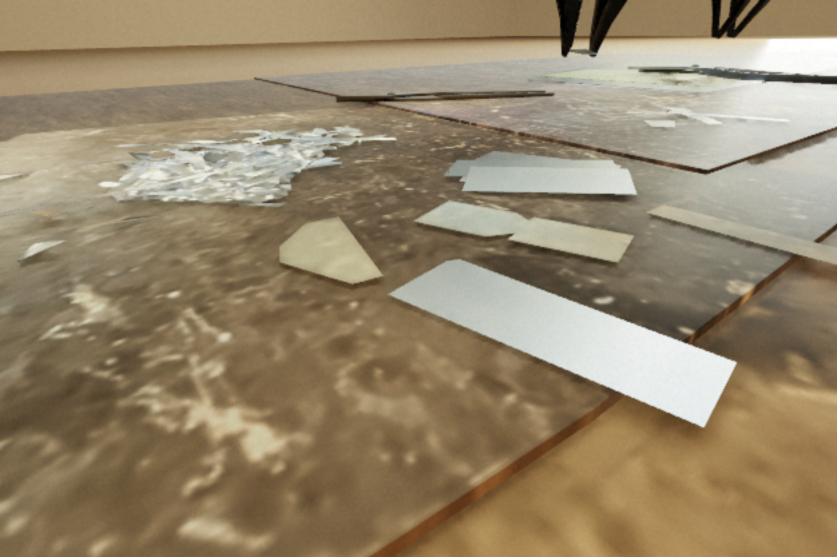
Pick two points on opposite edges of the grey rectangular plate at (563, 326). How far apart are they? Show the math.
Real size ~ 13.0 cm
Opposite edges: (427, 272), (720, 395)
Size in the image = sqrt((720 - 427)**2 + (395 - 272)**2) = 318 px
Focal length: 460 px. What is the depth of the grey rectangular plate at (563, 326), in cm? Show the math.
Depth = focal length * real size / size in the image = 460 * 13.0 / 318 = 18.8 cm
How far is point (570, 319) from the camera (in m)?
0.191
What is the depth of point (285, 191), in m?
0.352
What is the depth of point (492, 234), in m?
0.271
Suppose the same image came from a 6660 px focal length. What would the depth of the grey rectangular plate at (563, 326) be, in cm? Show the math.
Depth = focal length * real size / size in the image = 6660 * 13.0 / 318 = 272.3 cm
